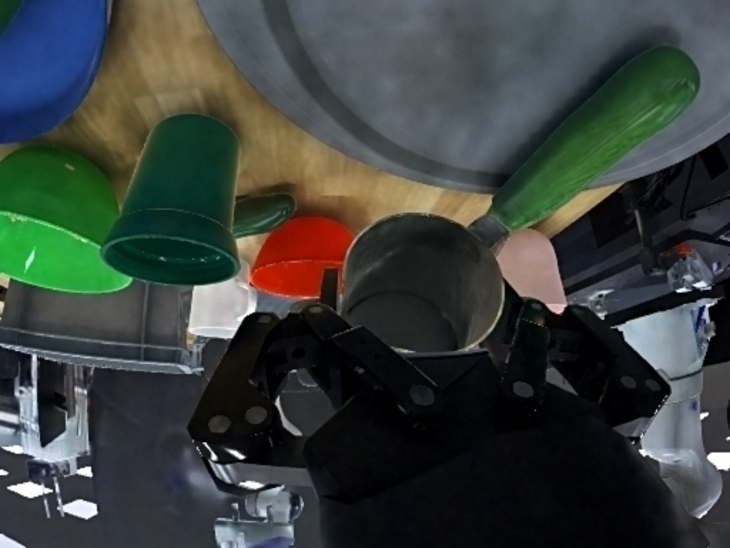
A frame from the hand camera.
front-most of the small green vegetable seen at (248, 210), the dark green cup seen at (183, 250) = dark green cup
camera depth of the big green vegetable seen at (623, 127) (inches) = 5.0
more remote of the spot at pixel (223, 401) and the spot at pixel (261, 24) = spot at pixel (261, 24)
line length the spot at pixel (639, 107) to the big green vegetable seen at (623, 127) (inches) = 0.6
the spot at pixel (69, 308) z-depth (inches) = 12.2
straight-line distance the small green vegetable seen at (248, 210) to the dark green cup seen at (183, 250) (inches) = 2.6
